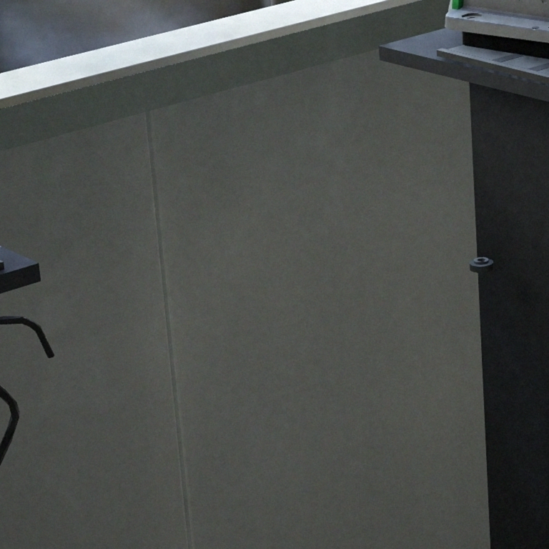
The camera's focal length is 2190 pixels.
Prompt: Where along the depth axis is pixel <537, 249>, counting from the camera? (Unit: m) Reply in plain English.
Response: Relative to the camera, pixel <537, 249> sits at a depth of 1.76 m.

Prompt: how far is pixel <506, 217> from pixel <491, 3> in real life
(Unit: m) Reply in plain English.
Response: The straight-line distance between pixel <491, 3> and pixel <506, 217> is 0.18 m.

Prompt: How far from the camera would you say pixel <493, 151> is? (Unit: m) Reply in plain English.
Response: The distance between the lens and pixel <493, 151> is 1.78 m.

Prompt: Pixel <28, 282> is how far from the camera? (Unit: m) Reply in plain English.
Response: Pixel <28, 282> sits 1.34 m from the camera.

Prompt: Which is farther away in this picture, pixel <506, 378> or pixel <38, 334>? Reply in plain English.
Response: Comparing pixel <38, 334> and pixel <506, 378>, the more distant object is pixel <506, 378>.

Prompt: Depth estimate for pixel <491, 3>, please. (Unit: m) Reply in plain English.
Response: Relative to the camera, pixel <491, 3> sits at a depth of 1.72 m.

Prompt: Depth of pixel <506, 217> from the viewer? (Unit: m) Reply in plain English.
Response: Seen from the camera, pixel <506, 217> lies at a depth of 1.79 m.

